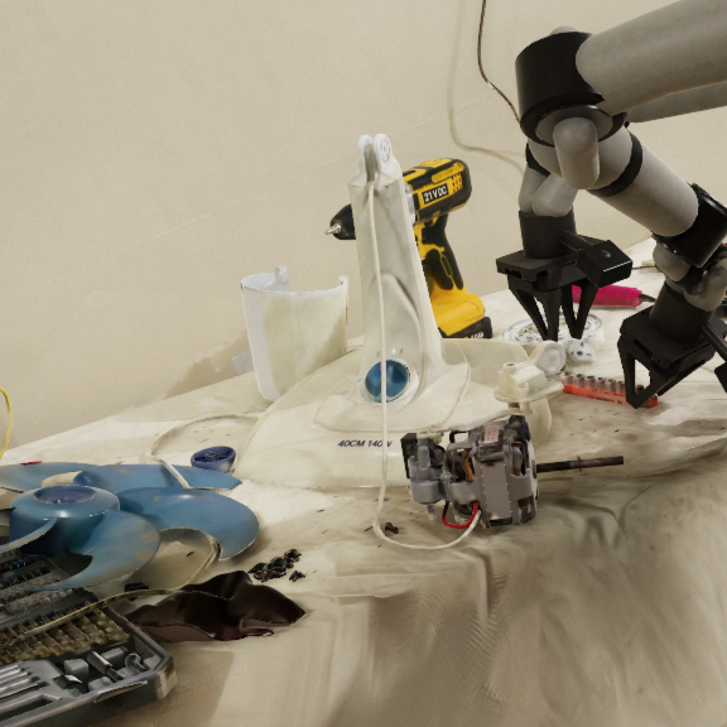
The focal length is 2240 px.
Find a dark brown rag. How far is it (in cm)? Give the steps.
Pixel: (236, 610)
Edge pixels: (126, 619), (289, 598)
Apparent size = √((289 - 126)² + (619 - 598)²) = 164 px
Real size ≈ 14.0 cm
Depth = focal length × real size / apparent size = 2240 × 14.0 / 164 = 191.2 cm
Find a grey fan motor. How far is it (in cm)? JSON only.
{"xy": [465, 480], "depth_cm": 203.3}
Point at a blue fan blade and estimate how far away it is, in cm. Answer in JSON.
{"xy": [39, 519], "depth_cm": 207.7}
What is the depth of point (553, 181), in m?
2.254
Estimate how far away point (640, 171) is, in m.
1.945
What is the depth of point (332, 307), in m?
2.406
